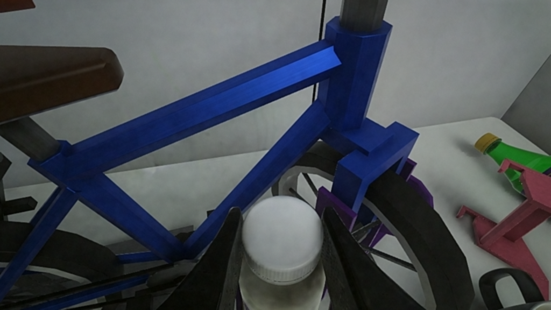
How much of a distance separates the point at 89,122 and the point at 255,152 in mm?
236

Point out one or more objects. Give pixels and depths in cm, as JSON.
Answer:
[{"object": "cradle", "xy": [514, 250], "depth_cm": 30.4}, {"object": "dark gray mug", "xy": [534, 294], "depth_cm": 21.1}, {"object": "bike", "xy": [62, 76], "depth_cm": 9.0}]

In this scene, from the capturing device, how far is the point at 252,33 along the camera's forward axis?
0.302m

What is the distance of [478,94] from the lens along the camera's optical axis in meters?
0.453

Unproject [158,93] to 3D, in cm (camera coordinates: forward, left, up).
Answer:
(33.0, 15.1, 7.9)

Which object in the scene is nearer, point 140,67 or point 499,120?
point 140,67

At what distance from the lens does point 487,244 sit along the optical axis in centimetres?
30.4

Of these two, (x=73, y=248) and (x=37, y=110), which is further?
(x=73, y=248)

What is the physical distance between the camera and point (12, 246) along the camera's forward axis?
0.148 m

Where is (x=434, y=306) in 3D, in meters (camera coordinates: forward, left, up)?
(0.153, -0.095, -0.090)

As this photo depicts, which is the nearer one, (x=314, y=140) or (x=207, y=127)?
(x=207, y=127)

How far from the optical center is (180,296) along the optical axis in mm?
79

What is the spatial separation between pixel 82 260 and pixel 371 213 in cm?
21.1

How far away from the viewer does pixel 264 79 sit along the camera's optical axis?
118mm

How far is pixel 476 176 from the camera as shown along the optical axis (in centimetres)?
39.3

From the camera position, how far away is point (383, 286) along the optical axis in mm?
84

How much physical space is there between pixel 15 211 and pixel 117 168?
23.2 centimetres

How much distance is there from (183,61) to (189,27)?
0.041 metres
